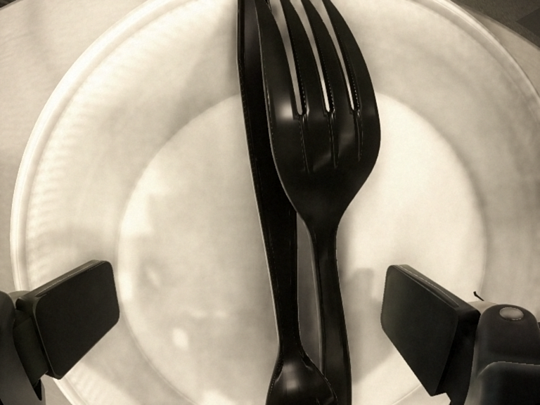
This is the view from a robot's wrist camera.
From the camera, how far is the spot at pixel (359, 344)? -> 0.097 m
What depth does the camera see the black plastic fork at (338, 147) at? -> 0.058 m
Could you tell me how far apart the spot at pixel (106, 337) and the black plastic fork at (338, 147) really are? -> 0.108 m
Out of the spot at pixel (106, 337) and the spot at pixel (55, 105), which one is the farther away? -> The spot at pixel (106, 337)
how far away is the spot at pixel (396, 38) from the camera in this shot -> 0.071 m
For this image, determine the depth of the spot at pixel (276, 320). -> 0.081 m
